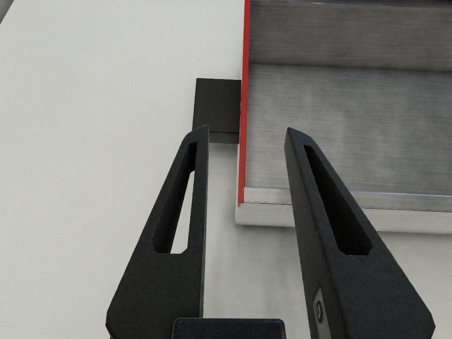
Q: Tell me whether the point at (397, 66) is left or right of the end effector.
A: right
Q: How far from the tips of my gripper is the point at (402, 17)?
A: approximately 16.1cm
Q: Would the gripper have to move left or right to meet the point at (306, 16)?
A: right
